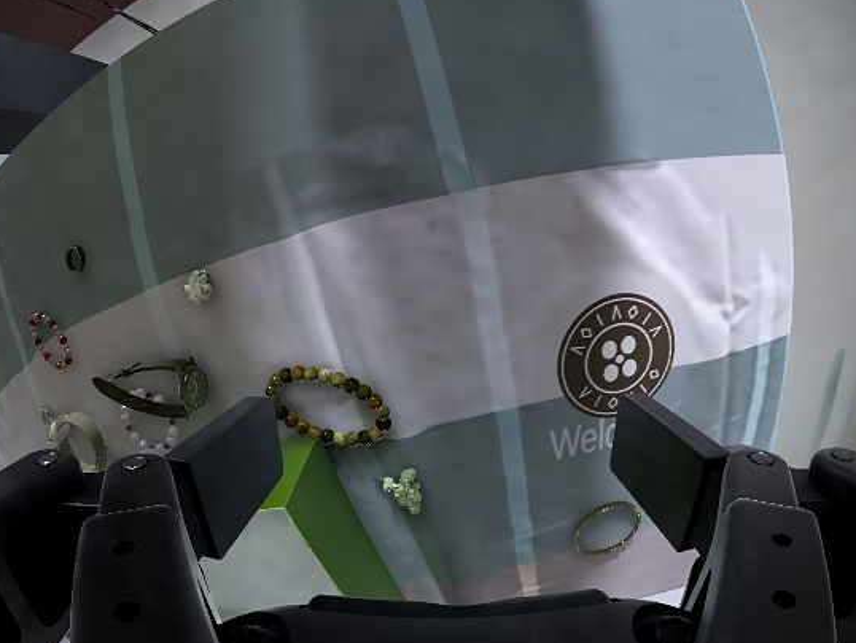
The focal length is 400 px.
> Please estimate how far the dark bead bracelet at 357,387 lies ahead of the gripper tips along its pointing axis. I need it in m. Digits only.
0.120
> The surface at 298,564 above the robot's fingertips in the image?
no
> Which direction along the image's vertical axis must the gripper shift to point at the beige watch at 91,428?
down
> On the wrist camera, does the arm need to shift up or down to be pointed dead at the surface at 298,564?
down
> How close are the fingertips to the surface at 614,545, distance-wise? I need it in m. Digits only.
0.283
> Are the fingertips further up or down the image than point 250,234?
down
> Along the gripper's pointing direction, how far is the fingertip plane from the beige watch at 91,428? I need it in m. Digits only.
0.122
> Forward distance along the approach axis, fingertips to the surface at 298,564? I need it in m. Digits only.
0.151
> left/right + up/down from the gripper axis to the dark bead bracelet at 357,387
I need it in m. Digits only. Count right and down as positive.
-0.050, 0.026
